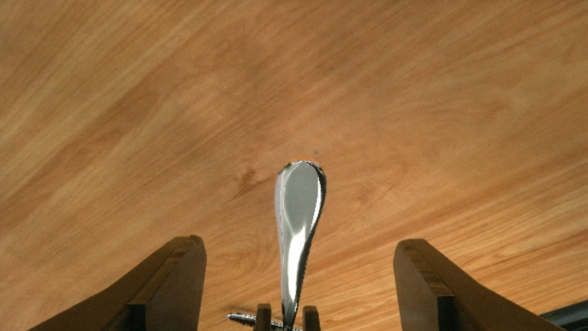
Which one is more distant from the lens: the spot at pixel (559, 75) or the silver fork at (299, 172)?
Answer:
spot at pixel (559, 75)
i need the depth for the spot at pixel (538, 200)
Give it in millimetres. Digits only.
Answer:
288
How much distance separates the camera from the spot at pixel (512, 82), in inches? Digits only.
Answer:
9.2
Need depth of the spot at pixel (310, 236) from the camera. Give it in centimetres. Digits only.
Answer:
22.0
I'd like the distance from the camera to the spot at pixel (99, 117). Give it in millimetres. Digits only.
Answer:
255
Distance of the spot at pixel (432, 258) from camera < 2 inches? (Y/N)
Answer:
N
